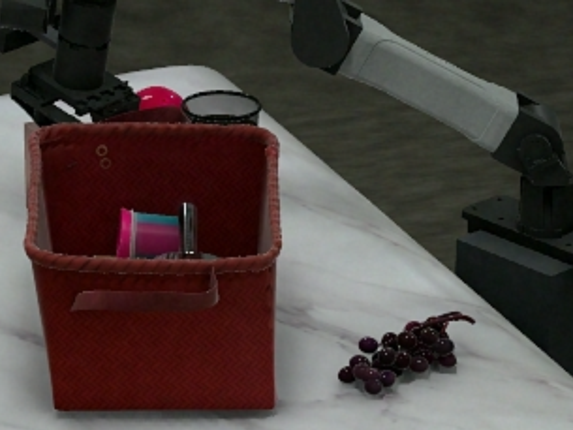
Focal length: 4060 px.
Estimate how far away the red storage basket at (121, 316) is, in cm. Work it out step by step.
True size ~ 24.1 cm
Edge pixels: (28, 258), (275, 258)
Apparent size = 275 - 28 = 247 px
Distance = focal length * true size / apparent size = 4060 * 24.1 / 247 = 396.1 cm
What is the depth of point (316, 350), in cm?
417.5
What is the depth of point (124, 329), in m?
3.977
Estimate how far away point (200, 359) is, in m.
3.997
